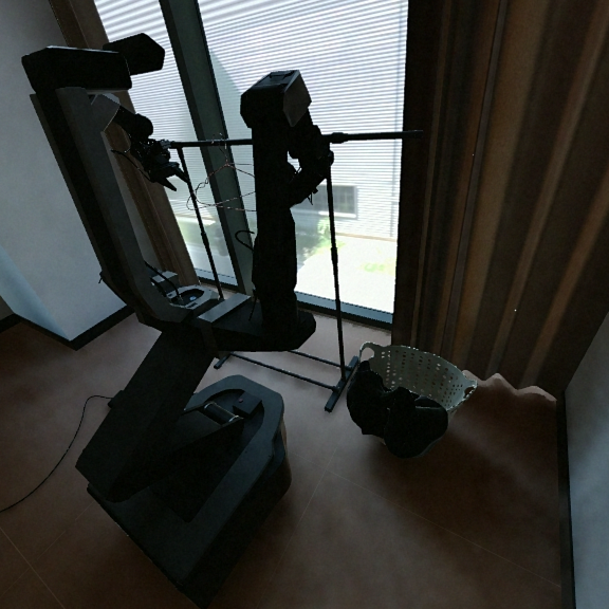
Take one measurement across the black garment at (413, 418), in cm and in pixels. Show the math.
Real span: about 21.1 cm
Edge pixels: (410, 390), (419, 456)
Apparent span = sqrt((419 - 410)^2 + (456 - 390)^2) = 67 px
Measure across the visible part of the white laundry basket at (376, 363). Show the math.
Real span: about 41.5 cm
Edge pixels: (363, 343), (465, 401)
Apparent span = sqrt((465 - 363)^2 + (401 - 343)^2) = 117 px
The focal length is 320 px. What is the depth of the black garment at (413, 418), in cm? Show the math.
Depth = focal length * real span / apparent span = 320 * 21.1 / 67 = 100.8 cm
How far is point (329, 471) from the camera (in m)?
1.265
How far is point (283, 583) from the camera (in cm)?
100.0
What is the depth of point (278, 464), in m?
1.050
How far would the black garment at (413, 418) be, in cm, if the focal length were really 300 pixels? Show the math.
Depth = focal length * real span / apparent span = 300 * 21.1 / 67 = 94.5 cm
